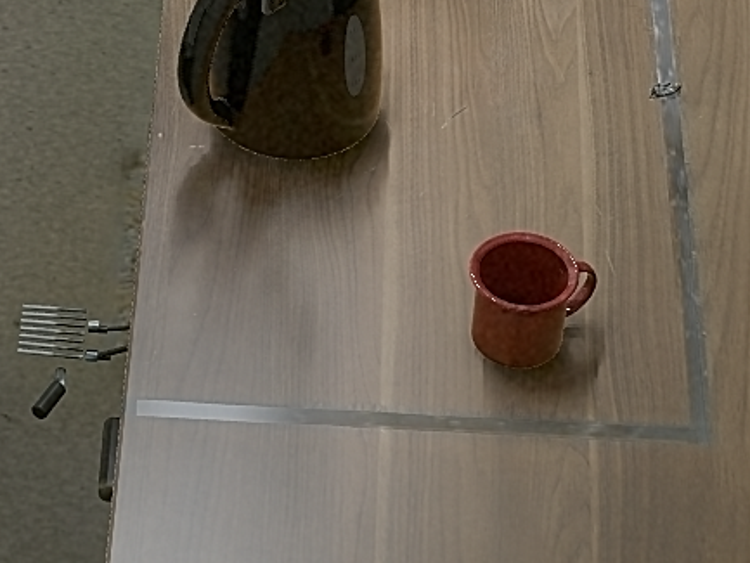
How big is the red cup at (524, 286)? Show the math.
Actual size ≈ 11.4 cm
Edges: (483, 355), (552, 241)
Size in the image = √((552 - 483)² + (355 - 241)²) = 133 px
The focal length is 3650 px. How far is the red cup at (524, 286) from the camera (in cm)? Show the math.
Distance from the camera = focal length · actual size / size in the image = 3650 · 11.4 / 133 = 312.9 cm
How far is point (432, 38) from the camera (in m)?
3.41
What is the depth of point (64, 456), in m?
4.14
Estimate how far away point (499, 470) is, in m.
3.00
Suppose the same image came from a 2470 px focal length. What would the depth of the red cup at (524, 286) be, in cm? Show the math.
Distance from the camera = focal length · actual size / size in the image = 2470 · 11.4 / 133 = 211.7 cm
